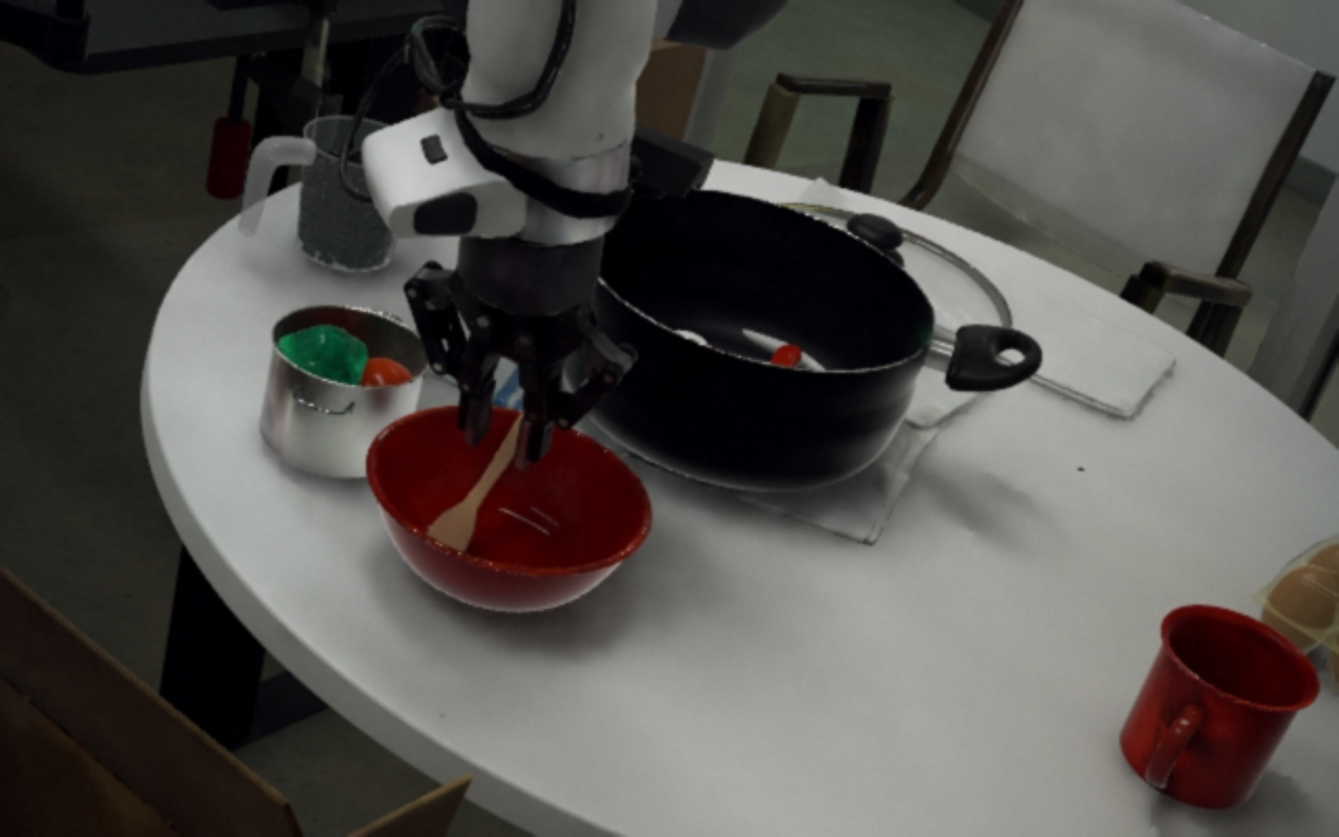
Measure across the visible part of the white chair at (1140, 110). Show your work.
Physical span: about 33.4 cm
Opposite edges: (1073, 252), (1189, 8)
Span in pixels = sqrt((1189 - 1073)^2 + (252 - 8)^2) = 270 px
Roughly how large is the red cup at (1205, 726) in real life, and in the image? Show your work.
Physical span: about 11.4 cm
Opposite edges: (1170, 796), (1258, 621)
Span in pixels = sqrt((1258 - 1170)^2 + (796 - 621)^2) = 196 px
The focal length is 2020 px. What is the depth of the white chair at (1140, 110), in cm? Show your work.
Depth = focal length * physical span / span in pixels = 2020 * 33.4 / 270 = 249.9 cm
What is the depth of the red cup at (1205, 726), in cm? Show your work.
Depth = focal length * physical span / span in pixels = 2020 * 11.4 / 196 = 117.5 cm
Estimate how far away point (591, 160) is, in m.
0.965
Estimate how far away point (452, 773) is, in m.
1.014
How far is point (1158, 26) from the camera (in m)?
2.477
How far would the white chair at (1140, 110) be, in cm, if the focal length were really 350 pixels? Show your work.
Depth = focal length * physical span / span in pixels = 350 * 33.4 / 270 = 43.3 cm
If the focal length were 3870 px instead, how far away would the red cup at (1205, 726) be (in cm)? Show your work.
Depth = focal length * physical span / span in pixels = 3870 * 11.4 / 196 = 225.1 cm
